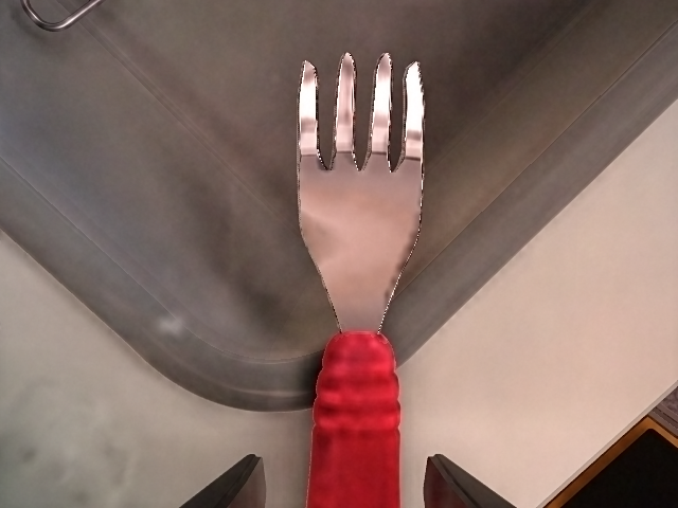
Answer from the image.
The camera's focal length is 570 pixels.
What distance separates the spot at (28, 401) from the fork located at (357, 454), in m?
0.07m
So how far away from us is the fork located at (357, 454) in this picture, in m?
0.11m
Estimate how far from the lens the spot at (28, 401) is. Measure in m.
0.12m
